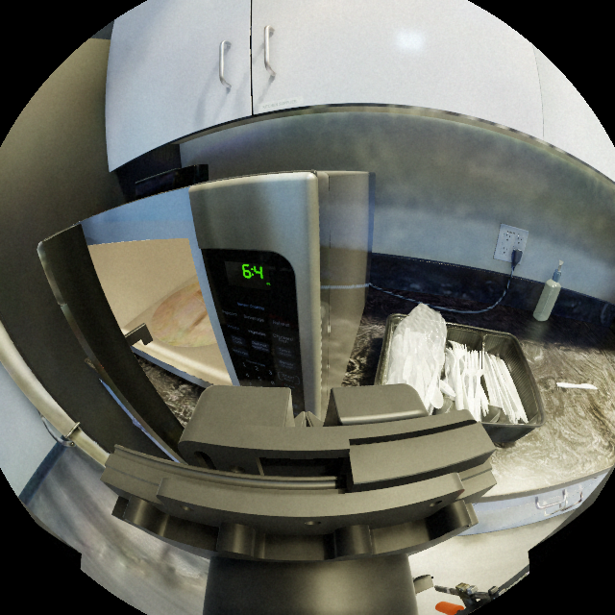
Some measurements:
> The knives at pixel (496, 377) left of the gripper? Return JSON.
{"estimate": false}
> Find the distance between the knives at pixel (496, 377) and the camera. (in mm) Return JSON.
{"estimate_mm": 347}
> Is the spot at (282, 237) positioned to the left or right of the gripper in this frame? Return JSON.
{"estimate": "left"}
